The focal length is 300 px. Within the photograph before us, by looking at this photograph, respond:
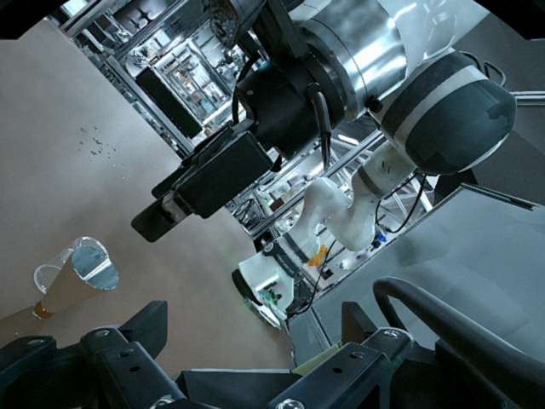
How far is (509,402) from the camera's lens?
2.68 inches

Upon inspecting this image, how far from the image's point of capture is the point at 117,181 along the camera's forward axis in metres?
0.674

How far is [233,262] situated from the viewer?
1.025 metres

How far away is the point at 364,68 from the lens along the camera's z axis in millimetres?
211

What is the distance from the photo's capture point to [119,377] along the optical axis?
2.78 inches

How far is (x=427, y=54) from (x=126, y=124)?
104.0 cm

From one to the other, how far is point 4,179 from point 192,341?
35.7 cm

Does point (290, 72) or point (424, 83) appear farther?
point (424, 83)

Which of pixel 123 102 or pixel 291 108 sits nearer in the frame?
pixel 291 108

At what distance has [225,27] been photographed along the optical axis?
0.722 ft

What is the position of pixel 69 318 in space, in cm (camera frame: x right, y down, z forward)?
(-22.5, 12.6, 33.4)

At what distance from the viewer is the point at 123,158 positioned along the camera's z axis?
0.805 meters

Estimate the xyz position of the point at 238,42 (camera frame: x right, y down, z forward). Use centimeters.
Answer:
(-2.8, -13.7, 25.5)

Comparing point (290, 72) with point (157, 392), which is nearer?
point (157, 392)

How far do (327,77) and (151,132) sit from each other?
48.50 inches

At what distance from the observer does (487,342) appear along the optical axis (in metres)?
0.042

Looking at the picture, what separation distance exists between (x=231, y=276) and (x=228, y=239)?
0.286 m
